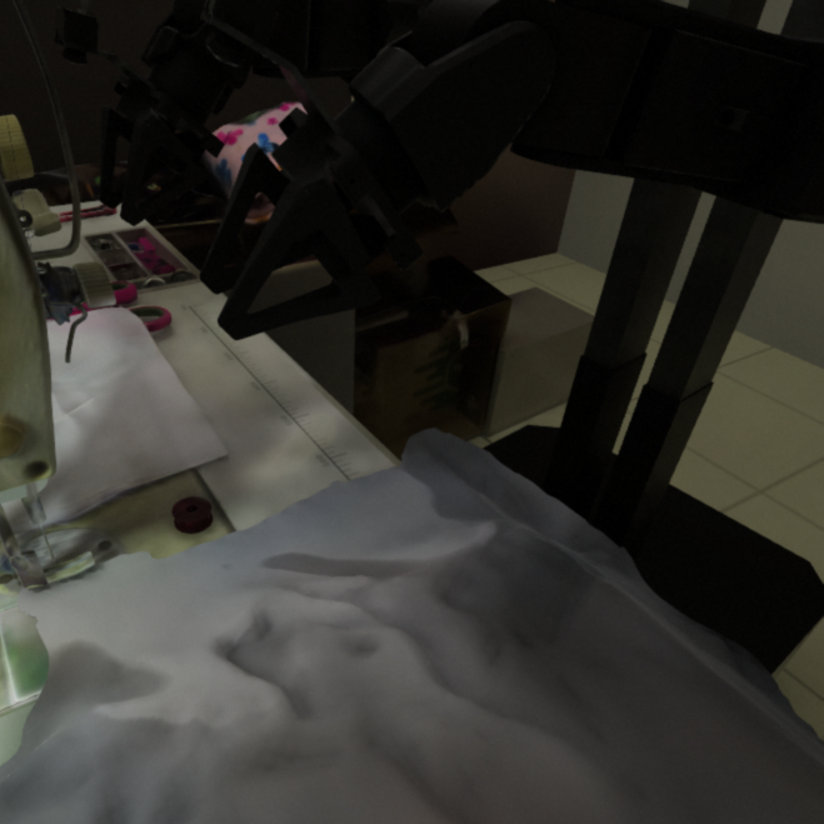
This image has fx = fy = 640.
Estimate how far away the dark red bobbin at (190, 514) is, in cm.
32.0
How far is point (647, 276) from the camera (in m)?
0.756
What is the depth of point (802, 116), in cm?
35.7
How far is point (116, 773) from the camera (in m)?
0.210
